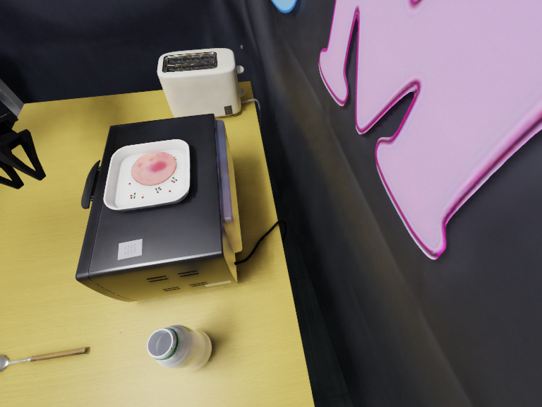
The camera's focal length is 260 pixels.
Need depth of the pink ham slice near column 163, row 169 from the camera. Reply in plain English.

The picture puts the pink ham slice near column 163, row 169 at a depth of 49.9cm.

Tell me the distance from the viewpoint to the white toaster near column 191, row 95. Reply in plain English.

In this image, the depth of the white toaster near column 191, row 95 is roughly 77.9cm.

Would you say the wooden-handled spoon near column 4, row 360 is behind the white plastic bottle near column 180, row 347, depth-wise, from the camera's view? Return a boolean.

True

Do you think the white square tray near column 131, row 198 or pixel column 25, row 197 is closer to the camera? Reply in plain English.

From the camera's viewpoint, the closer of the white square tray near column 131, row 198 and pixel column 25, row 197 is the white square tray near column 131, row 198.

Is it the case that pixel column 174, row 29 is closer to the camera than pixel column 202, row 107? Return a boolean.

False

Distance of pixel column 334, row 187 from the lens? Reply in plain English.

The camera sees pixel column 334, row 187 at a depth of 58.8cm.

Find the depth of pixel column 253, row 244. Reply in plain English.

In this image, the depth of pixel column 253, row 244 is roughly 63.9cm.

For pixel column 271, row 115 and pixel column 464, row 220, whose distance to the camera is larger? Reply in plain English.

Of the pair pixel column 271, row 115 and pixel column 464, row 220, the one farther out is pixel column 271, row 115.

